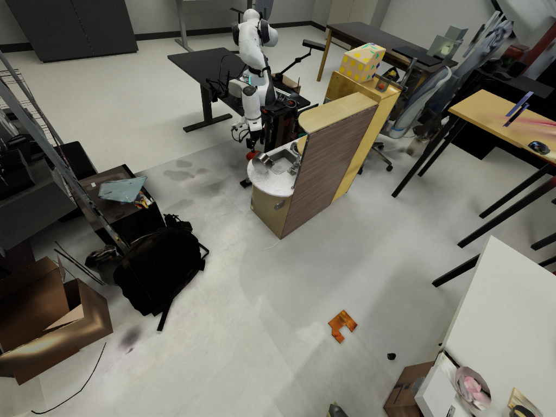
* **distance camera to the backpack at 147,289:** 1.33 m
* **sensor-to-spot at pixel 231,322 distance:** 1.46 m
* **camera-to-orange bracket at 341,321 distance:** 1.55 m
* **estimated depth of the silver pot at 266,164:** 1.43 m
